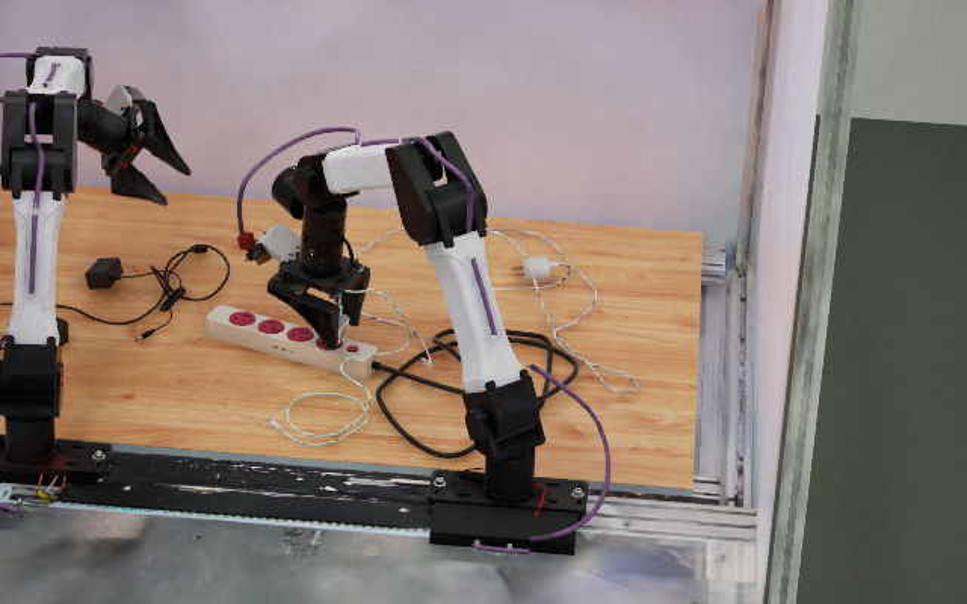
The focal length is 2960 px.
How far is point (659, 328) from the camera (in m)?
4.17
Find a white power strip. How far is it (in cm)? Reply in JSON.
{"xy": [248, 331], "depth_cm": 406.0}
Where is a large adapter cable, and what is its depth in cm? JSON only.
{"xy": [165, 284], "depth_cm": 417.3}
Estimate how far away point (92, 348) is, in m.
4.06
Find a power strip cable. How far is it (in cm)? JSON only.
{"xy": [393, 370], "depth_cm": 400.8}
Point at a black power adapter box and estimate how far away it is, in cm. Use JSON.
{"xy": [109, 269], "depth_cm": 418.7}
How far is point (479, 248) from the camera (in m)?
3.68
